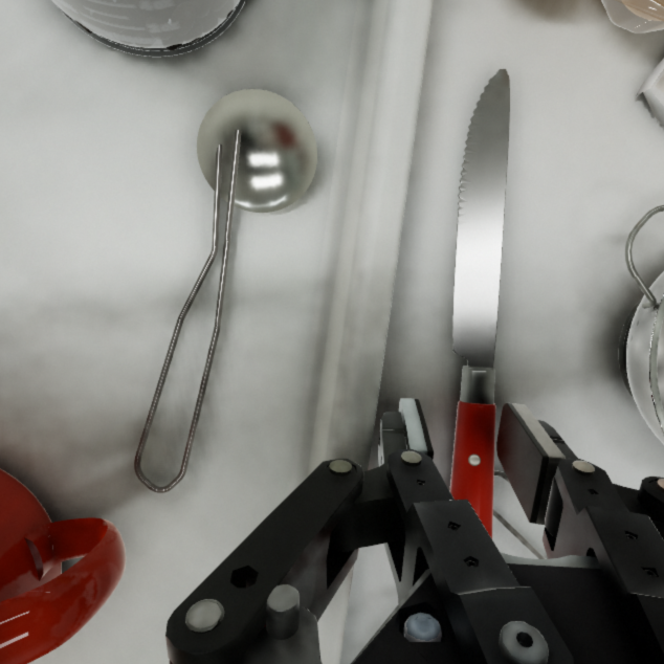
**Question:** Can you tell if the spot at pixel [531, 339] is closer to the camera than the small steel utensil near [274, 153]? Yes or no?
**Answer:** no

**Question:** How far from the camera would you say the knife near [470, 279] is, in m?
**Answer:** 0.176 meters.

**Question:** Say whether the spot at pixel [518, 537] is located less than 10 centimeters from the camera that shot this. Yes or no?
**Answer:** no

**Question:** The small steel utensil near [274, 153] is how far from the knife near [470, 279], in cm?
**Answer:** approx 8.4 centimeters

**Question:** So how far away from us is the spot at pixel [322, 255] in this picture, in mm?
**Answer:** Maybe 167 millimeters.

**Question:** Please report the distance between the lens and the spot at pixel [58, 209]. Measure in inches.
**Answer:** Approximately 6.1 inches.

